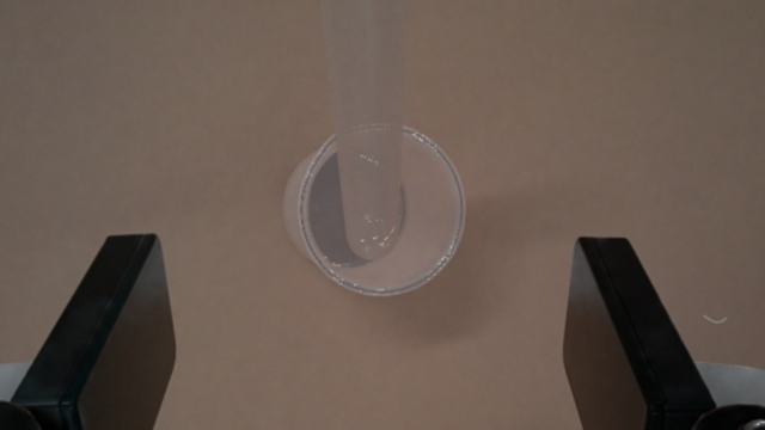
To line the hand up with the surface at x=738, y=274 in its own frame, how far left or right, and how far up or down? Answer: Right 14.4 centimeters, down 11.5 centimeters.
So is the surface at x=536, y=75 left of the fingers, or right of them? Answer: Right.
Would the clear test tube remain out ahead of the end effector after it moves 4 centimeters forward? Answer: Yes.
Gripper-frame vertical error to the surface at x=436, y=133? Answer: Down 5.3 centimeters.
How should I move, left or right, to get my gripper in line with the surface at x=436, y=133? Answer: Right.
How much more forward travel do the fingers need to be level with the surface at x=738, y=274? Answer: 18.1 centimeters.
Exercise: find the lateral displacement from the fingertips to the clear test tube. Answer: Left 0.4 centimeters.
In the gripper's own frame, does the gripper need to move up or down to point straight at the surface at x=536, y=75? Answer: Down.
